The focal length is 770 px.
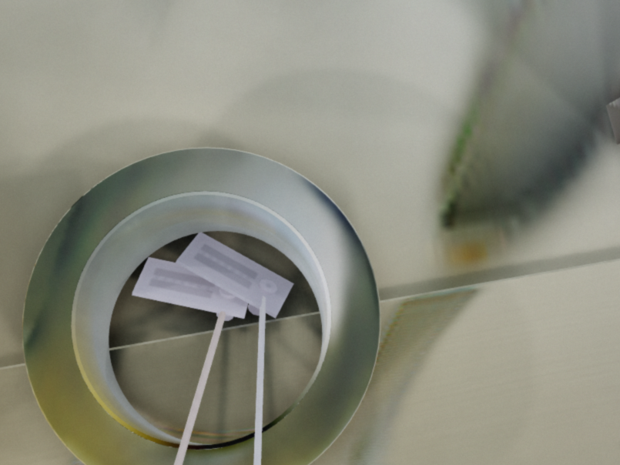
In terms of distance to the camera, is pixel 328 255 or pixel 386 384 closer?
pixel 328 255

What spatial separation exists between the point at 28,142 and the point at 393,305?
14.3 cm

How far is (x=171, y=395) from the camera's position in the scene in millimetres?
260

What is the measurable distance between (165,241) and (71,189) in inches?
1.59

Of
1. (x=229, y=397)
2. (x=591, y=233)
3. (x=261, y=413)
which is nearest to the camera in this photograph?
(x=261, y=413)

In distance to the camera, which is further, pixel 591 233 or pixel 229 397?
pixel 591 233

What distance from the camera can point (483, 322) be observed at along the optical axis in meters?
0.267

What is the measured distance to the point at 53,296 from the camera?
0.222 m

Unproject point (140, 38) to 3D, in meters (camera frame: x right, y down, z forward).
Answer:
(-0.062, -0.071, 0.279)

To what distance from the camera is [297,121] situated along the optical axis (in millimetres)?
279

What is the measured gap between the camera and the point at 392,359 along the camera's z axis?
26.5cm

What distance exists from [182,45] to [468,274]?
13.3cm

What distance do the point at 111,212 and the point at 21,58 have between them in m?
0.087

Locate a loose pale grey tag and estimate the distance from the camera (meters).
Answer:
(263,285), 0.263 meters

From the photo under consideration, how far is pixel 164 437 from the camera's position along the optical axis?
0.754ft

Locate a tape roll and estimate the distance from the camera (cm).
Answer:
(220, 176), 23.2 cm

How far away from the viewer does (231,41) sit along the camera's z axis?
281mm

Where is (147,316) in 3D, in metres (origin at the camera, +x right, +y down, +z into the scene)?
(-0.058, 0.030, 0.271)

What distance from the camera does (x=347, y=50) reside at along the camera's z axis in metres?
0.283
